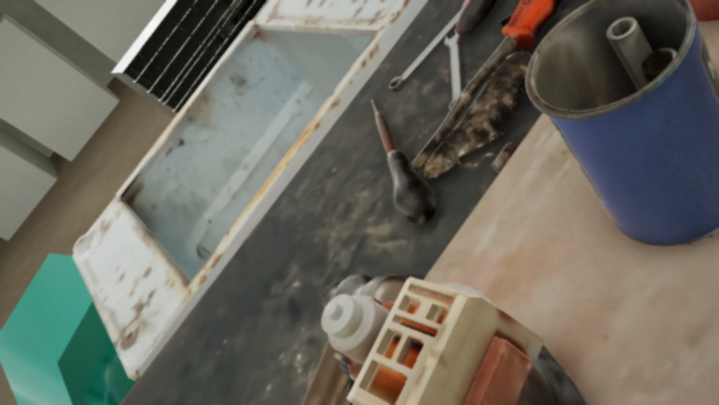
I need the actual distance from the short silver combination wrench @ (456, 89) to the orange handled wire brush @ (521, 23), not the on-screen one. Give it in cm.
around 7.4 cm
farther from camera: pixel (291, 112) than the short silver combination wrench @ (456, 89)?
yes
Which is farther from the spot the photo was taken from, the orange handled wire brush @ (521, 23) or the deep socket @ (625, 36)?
the orange handled wire brush
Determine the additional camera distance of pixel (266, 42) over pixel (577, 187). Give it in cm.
around 63.4 cm
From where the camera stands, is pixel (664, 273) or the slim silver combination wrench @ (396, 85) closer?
pixel (664, 273)
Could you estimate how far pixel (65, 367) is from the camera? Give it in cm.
around 150.4 cm
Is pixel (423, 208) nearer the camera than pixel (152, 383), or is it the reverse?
pixel (423, 208)
